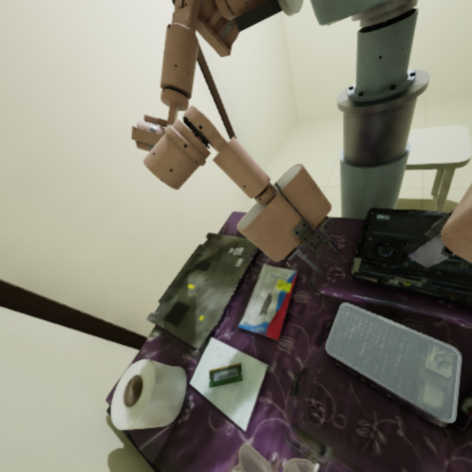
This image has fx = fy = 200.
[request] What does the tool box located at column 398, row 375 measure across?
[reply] To grasp the tool box located at column 398, row 375, the gripper must open about 104 millimeters.
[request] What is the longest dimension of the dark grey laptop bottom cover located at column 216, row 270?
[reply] The true length of the dark grey laptop bottom cover located at column 216, row 270, not its pixel size, is 313 millimeters.
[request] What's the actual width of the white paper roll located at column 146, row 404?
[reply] The white paper roll located at column 146, row 404 is roughly 124 millimeters across.
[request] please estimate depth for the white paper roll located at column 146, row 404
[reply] Along the camera's viewing axis, the white paper roll located at column 146, row 404 is 318 millimeters out.
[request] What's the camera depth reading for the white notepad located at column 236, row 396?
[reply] From the look of it, the white notepad located at column 236, row 396 is 365 millimeters from the camera.
